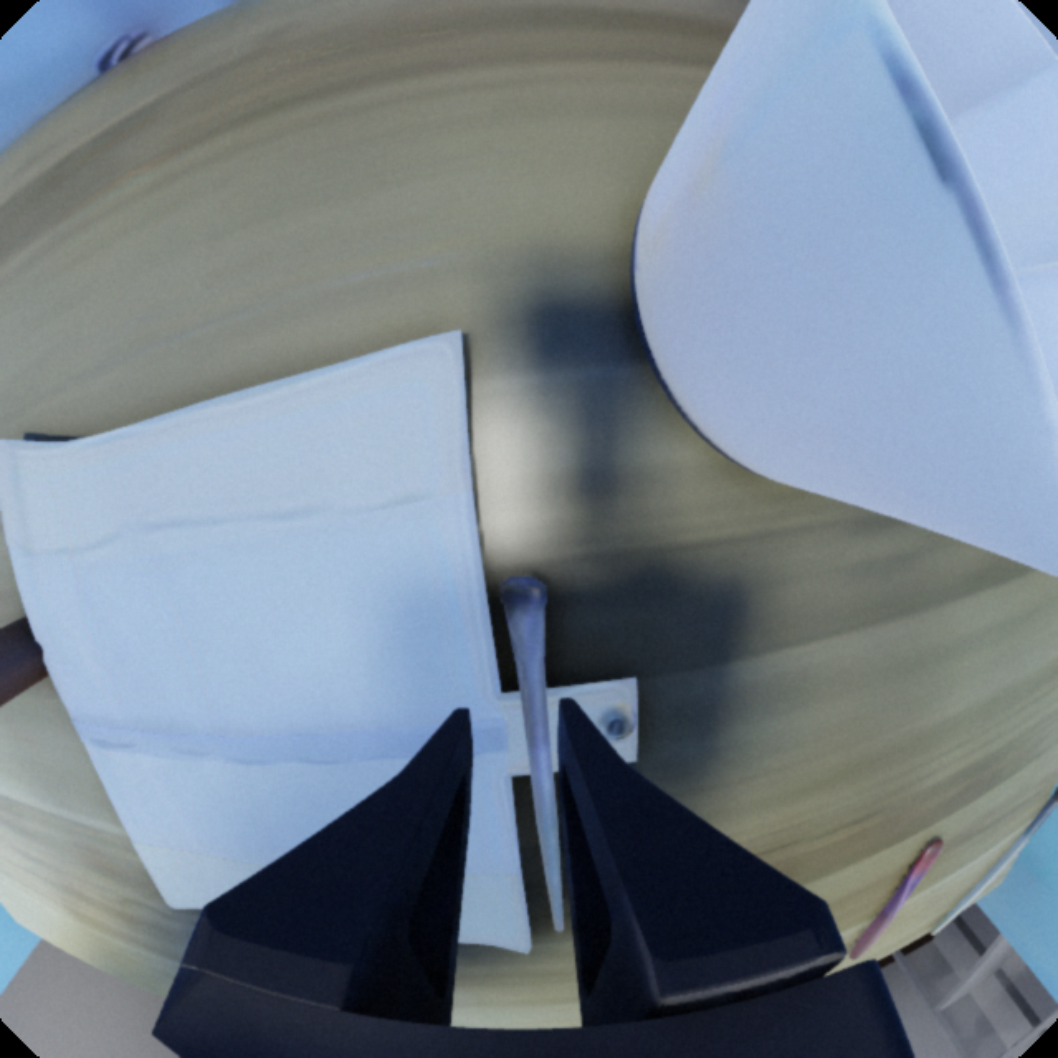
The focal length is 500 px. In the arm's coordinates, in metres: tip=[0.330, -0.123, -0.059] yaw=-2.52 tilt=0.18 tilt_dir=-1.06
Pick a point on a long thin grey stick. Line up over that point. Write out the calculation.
Long thin grey stick: pixel (524, 617)
Spot straight below the gripper: (513, 659)
Gap right in the picture ≈ 0.004 m
Gap up in the picture ≈ 0.016 m
Picture right, in the arm's axes = (cos(yaw), sin(yaw)) = (cos(-2.52), sin(-2.52)) = (-0.813, -0.582)
Picture up, in the arm's axes = (-sin(yaw), cos(yaw)) = (0.582, -0.813)
Move = gap right × picture right + gap up × picture up = 0.004 × (-0.813, -0.582) + 0.016 × (0.582, -0.813) = (0.006, -0.015) m
New position = tip + move = (0.330, -0.123) + (0.006, -0.015) = (0.336, -0.138) m
Distance to move = √(0.006² + (-0.015)²) = 0.016 m
Lined up already (within 0.02 m)? 0.016 < 0.02, so yes
